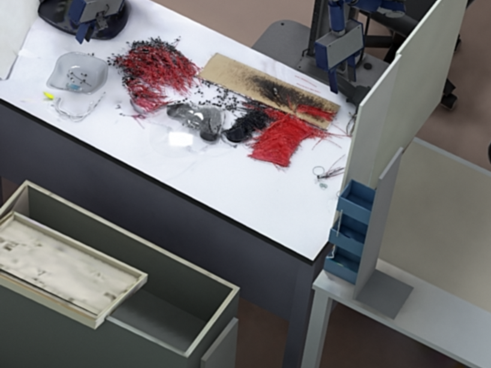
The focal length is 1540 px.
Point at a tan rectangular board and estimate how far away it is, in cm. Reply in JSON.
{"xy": [256, 80], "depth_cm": 449.0}
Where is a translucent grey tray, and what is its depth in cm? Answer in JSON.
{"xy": [78, 59], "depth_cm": 445.6}
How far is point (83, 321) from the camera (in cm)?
395.8
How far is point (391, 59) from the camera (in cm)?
548.6
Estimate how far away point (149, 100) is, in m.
4.396
